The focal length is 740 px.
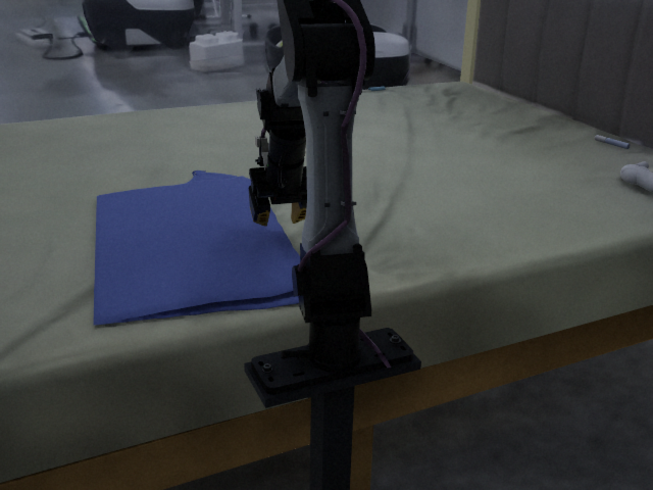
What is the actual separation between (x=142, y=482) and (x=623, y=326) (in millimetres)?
918

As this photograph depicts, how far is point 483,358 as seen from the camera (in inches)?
49.80

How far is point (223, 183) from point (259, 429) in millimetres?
545

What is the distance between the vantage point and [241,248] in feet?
3.934

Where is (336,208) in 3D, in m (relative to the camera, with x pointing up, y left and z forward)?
(0.042, -0.011, 0.850)

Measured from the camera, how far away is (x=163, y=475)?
106.6 centimetres

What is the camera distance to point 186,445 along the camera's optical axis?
3.484ft

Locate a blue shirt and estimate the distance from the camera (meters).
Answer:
(190, 266), 1.138 meters

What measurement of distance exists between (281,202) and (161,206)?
29.4 cm

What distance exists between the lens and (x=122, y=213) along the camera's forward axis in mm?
1332

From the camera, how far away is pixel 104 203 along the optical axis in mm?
1380

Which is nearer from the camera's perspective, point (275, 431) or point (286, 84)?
point (286, 84)

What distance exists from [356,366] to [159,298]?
321mm

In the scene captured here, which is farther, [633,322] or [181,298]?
[633,322]

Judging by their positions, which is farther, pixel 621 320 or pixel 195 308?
pixel 621 320

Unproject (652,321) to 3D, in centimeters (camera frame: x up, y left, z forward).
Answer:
(-14.8, -63.5, 143.6)

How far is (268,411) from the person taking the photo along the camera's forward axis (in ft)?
3.622

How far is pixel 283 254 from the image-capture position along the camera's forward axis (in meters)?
1.184
